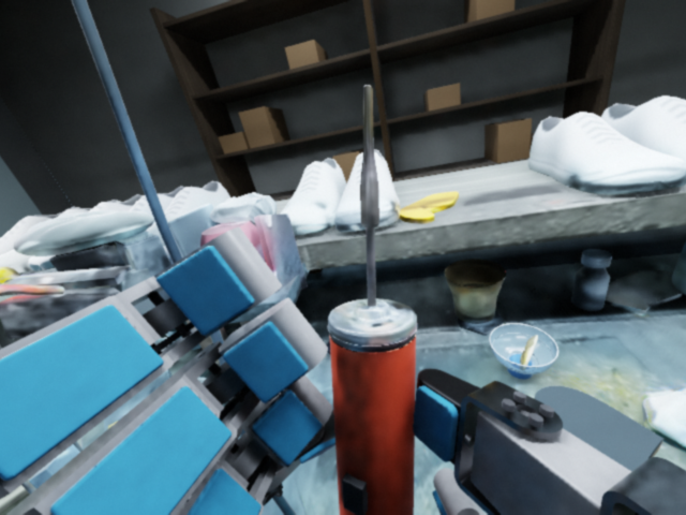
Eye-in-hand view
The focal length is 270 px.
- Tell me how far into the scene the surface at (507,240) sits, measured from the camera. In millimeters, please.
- 320 millimeters
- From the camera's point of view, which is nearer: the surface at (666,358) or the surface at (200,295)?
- the surface at (200,295)
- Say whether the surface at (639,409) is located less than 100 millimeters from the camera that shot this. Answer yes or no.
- no
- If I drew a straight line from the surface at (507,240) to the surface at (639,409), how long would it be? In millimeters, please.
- 226 millimeters
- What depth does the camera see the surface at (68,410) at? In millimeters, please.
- 67 millimeters
